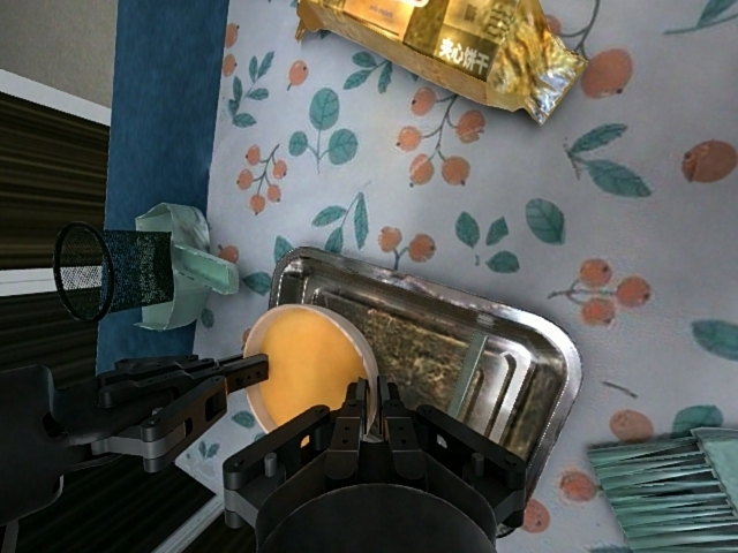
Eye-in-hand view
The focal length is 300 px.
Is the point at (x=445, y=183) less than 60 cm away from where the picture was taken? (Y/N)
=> Y.
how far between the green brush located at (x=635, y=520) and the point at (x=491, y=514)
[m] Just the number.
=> 0.183
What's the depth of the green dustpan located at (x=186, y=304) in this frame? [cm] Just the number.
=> 32.2
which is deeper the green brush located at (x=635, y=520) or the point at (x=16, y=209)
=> point at (x=16, y=209)
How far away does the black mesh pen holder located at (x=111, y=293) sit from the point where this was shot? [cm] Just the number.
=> 25.3
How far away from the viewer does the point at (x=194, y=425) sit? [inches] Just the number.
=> 6.8
